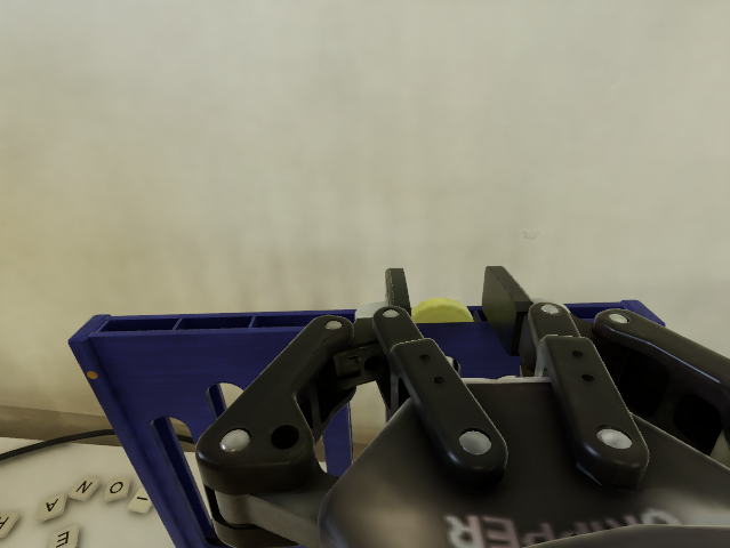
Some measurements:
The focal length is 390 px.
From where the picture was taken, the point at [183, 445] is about 50.7 cm away.
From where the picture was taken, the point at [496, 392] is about 9.3 cm away.
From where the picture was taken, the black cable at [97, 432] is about 41.8 cm away.
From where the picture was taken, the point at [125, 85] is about 28.6 cm away.
